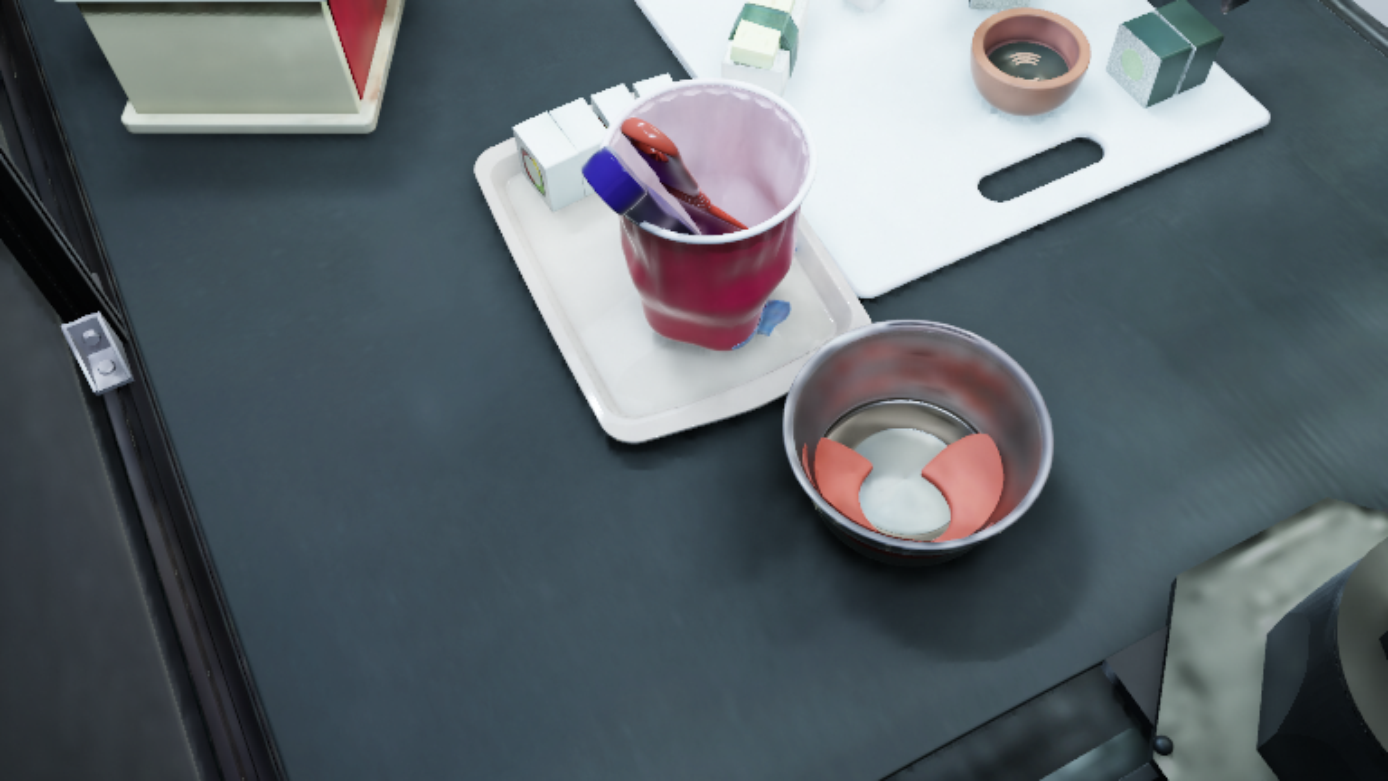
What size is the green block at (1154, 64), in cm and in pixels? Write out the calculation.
True span ≈ 4.6 cm
Edges: (1117, 33), (1178, 85)
Span in the image = √((1178 - 1117)² + (85 - 33)²) = 80 px
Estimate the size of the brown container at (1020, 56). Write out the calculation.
True span ≈ 6.4 cm
Edges: (970, 54), (1085, 70)
Span in the image = √((1085 - 970)² + (70 - 54)²) = 116 px
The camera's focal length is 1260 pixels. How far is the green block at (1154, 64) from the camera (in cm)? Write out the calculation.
Distance from the camera = focal length · true span / span in the image = 1260 · 4.6 / 80 = 72.5 cm
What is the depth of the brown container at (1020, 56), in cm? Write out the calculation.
Distance from the camera = focal length · true span / span in the image = 1260 · 6.4 / 116 = 69.5 cm
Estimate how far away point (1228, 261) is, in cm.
67.4
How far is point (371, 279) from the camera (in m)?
0.684
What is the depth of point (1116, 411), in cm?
62.5
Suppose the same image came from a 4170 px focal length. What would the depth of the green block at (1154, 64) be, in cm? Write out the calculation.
Distance from the camera = focal length · true span / span in the image = 4170 · 4.6 / 80 = 239.8 cm
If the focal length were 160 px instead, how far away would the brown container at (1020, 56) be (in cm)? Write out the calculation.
Distance from the camera = focal length · true span / span in the image = 160 · 6.4 / 116 = 8.8 cm
